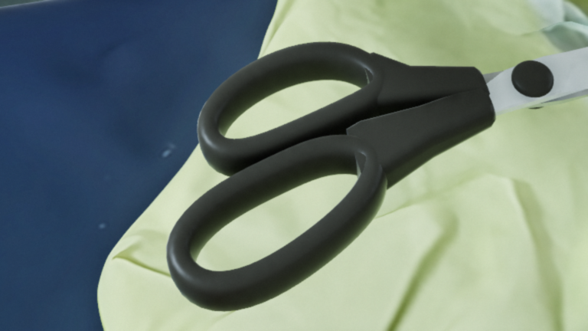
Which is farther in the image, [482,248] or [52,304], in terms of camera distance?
[52,304]

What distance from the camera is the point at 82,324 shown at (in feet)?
1.245

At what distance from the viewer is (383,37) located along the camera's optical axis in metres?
0.413

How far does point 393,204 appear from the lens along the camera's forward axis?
0.373m

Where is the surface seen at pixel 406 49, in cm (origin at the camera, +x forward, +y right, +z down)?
(40.8, 3.8, -3.9)

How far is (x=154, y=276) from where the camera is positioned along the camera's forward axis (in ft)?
1.164

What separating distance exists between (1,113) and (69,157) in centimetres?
3.7

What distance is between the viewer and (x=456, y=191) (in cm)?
37.0

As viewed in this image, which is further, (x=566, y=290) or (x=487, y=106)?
(x=566, y=290)

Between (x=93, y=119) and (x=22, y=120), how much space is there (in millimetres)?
27

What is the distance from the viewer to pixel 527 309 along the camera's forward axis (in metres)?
0.344

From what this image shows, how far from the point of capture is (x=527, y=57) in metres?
0.401

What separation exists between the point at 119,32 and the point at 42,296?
117 millimetres

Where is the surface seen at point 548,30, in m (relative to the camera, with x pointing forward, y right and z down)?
(0.407, 0.085, -0.045)

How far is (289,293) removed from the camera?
346 millimetres

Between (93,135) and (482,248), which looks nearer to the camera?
(482,248)

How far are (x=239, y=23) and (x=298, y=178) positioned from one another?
162 millimetres
